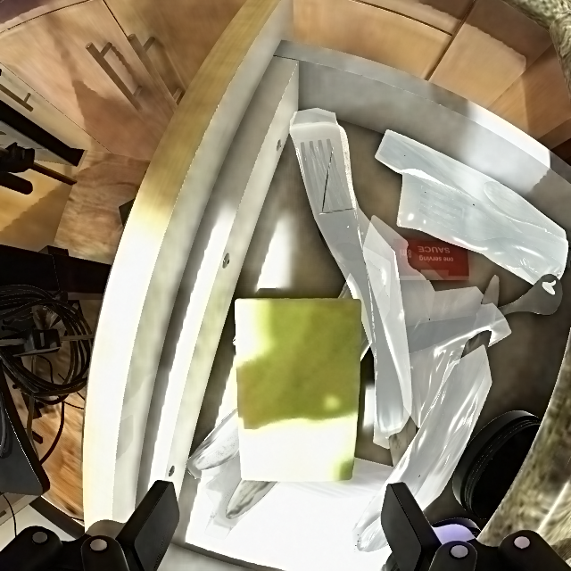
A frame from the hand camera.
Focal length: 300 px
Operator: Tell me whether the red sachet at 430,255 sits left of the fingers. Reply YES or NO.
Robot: NO.
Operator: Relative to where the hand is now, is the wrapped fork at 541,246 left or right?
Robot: Right, no doubt.
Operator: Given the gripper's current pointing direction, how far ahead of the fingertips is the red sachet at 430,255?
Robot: That'd be 7 centimetres.
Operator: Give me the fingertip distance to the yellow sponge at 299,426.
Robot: That's about 5 centimetres.
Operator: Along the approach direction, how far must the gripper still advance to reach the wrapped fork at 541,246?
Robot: About 6 centimetres along the axis.
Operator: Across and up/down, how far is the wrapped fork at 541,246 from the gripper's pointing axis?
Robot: Go 19 centimetres to the right and 11 centimetres up.
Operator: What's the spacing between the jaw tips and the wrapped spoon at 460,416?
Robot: Looks like 14 centimetres.
